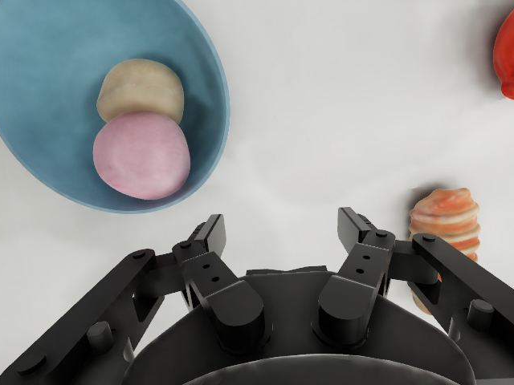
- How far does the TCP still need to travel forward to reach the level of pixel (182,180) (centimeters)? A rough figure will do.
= 3
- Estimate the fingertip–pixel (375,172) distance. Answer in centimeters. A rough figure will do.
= 14
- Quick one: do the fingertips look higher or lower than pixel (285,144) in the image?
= lower
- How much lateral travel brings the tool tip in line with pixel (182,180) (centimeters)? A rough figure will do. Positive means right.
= -7
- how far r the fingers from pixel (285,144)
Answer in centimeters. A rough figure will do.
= 10
